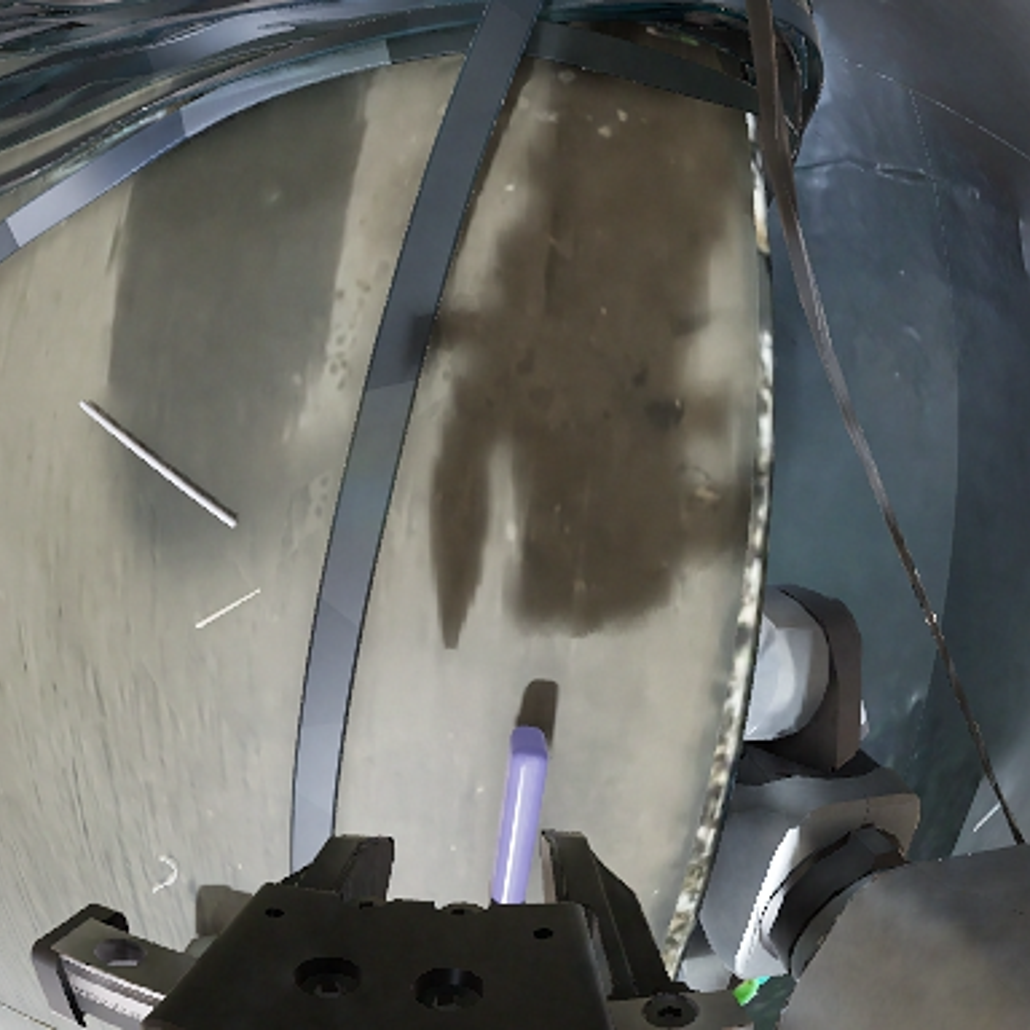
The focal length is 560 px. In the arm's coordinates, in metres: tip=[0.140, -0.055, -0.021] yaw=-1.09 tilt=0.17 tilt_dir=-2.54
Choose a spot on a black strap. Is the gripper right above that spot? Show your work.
Black strap: at (430, 207)
Spot straight below the gripper: (475, 756)
Error right in the picture: about -0.013 m
Error up in the picture: about 0.172 m
Picture right, in the arm's axes = (cos(yaw), sin(yaw)) = (cos(-1.09), sin(-1.09)) = (0.462, -0.887)
Picture up, in the arm's axes = (-sin(yaw), cos(yaw)) = (0.887, 0.462)
Move = error right * picture right + error up * picture up = -0.013 * (0.462, -0.887) + 0.172 * (0.887, 0.462) = (0.147, 0.091) m
Target = tip + move = (0.140, -0.055) + (0.147, 0.091) = (0.287, 0.036) m
Distance to move = sqrt(0.147^2 + 0.091^2) = 0.173 m
Lined up (within 0.02 m)? 0.173 >= 0.02, so no
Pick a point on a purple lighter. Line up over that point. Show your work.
Purple lighter: at (535, 763)
Spot straight below the gripper: (475, 756)
Error right in the picture: about 0.018 m
Error up in the picture: about 0.009 m
Picture right, in the arm's axes = (cos(yaw), sin(yaw)) = (cos(-1.09), sin(-1.09)) = (0.462, -0.887)
Picture up, in the arm's axes = (-sin(yaw), cos(yaw)) = (0.887, 0.462)
Move = error right * picture right + error up * picture up = 0.018 * (0.462, -0.887) + 0.009 * (0.887, 0.462) = (0.016, -0.012) m
Target = tip + move = (0.140, -0.055) + (0.016, -0.012) = (0.156, -0.067) m
Distance to move = sqrt(0.016^2 + (-0.012)^2) = 0.02000 m
Already lined up (within 0.02 m)? 0.02000 >= 0.02, so no
